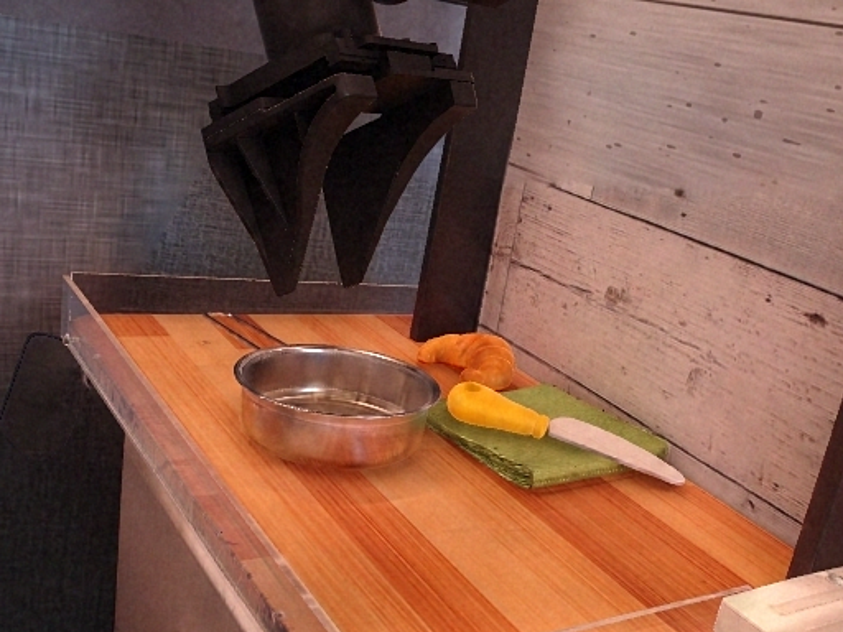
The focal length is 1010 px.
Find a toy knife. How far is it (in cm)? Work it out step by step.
Location: (466, 402)
Opposite edges: (448, 395), (678, 471)
Span in pixels = √((678 - 448)² + (471 - 395)²) = 242 px
Physical span ≈ 12.4 cm
Depth = focal length · physical span / span in pixels = 1010 · 12.4 / 242 = 51.8 cm
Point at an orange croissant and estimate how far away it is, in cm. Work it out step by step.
Location: (473, 349)
Opposite edges: (423, 345), (515, 368)
Span in pixels = √((515 - 423)² + (368 - 345)²) = 95 px
Physical span ≈ 6.0 cm
Depth = focal length · physical span / span in pixels = 1010 · 6.0 / 95 = 63.8 cm
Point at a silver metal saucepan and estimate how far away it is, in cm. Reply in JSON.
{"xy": [387, 405], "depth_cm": 53.5}
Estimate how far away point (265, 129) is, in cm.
47.4
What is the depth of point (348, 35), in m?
0.448
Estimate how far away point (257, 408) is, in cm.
46.1
